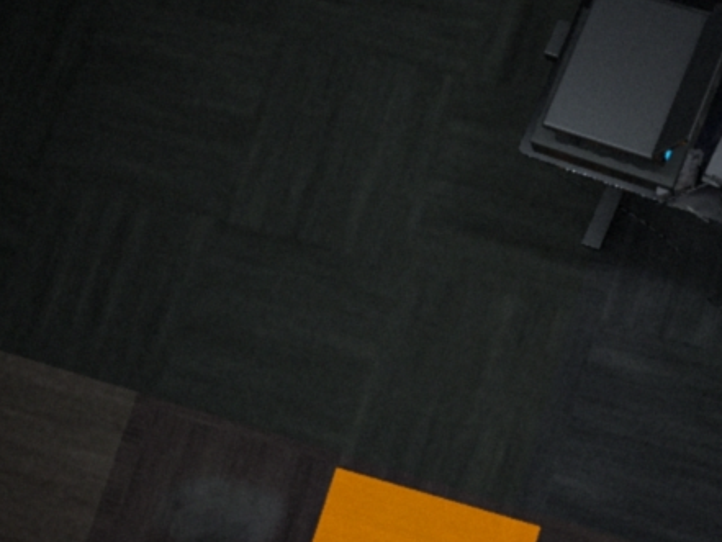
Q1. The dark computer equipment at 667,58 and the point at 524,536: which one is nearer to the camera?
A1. dark computer equipment at 667,58

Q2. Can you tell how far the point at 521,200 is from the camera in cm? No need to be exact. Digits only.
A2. 473

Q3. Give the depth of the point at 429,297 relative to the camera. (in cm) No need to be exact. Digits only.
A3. 473

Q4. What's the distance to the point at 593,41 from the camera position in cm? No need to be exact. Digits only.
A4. 378

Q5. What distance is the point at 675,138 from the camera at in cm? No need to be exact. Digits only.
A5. 354

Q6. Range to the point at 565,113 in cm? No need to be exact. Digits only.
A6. 375

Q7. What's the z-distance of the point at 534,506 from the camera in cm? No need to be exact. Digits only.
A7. 450

